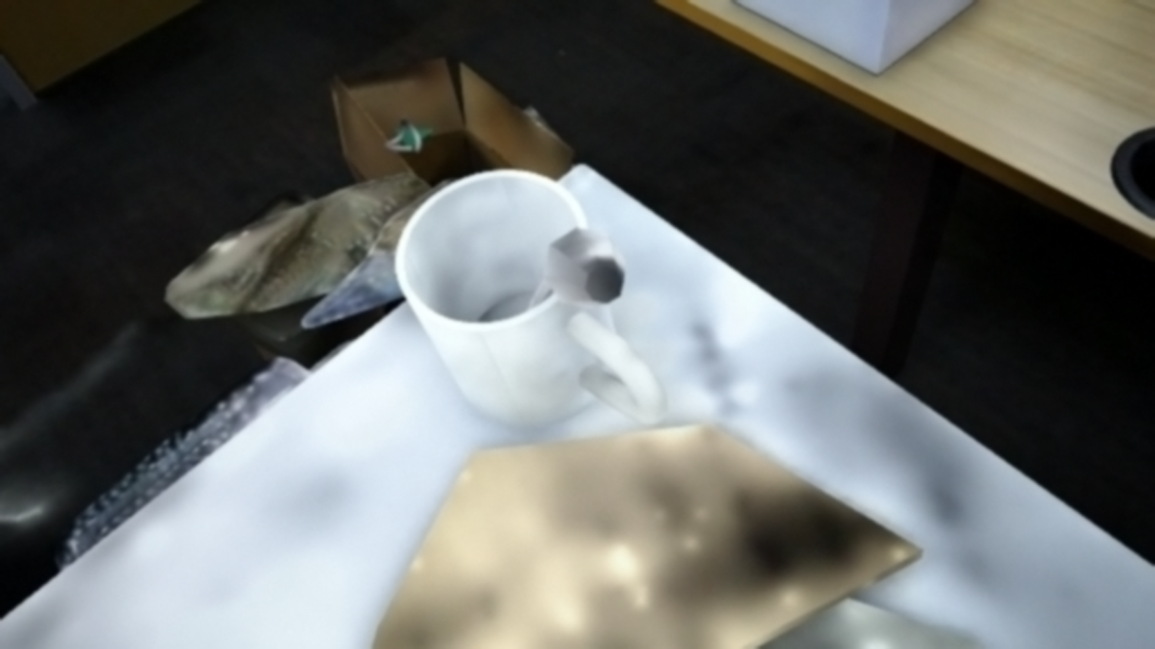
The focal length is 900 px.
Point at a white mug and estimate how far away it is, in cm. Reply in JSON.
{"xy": [515, 356], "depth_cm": 30.7}
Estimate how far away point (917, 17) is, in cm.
62.6
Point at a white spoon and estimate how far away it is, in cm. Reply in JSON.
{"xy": [596, 264], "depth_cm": 22.8}
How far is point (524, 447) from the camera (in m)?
0.343
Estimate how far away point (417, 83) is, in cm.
155.4
